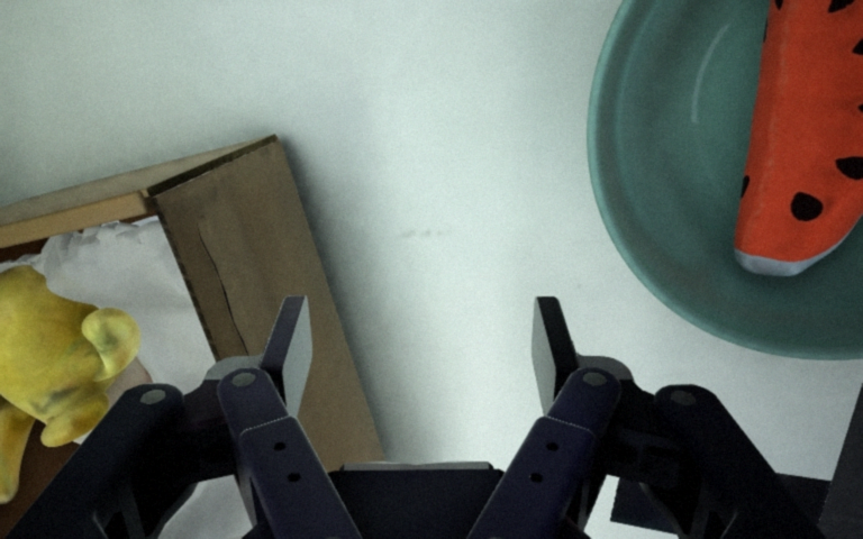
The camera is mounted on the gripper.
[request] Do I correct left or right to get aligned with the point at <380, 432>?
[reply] left
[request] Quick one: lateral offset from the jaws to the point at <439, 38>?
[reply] right: 7mm
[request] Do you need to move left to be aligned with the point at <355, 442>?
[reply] yes
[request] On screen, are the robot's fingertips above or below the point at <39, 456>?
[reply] above
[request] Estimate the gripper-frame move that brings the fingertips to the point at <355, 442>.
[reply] left: 36mm, down: 134mm, forward: 95mm
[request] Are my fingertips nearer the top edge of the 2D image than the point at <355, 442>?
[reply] yes
